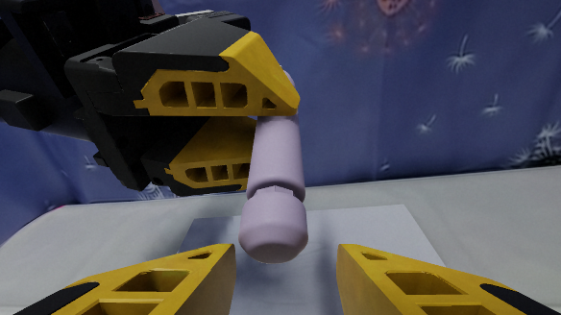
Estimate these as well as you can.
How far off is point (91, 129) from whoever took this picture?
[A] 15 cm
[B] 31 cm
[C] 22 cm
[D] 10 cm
D

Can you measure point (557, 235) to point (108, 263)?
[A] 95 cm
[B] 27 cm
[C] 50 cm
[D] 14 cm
C

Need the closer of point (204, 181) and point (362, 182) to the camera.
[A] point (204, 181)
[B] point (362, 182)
A

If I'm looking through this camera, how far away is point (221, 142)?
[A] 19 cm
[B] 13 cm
B

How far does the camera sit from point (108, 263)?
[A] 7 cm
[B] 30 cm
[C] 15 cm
B

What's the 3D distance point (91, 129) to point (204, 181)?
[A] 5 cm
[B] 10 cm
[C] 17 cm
A

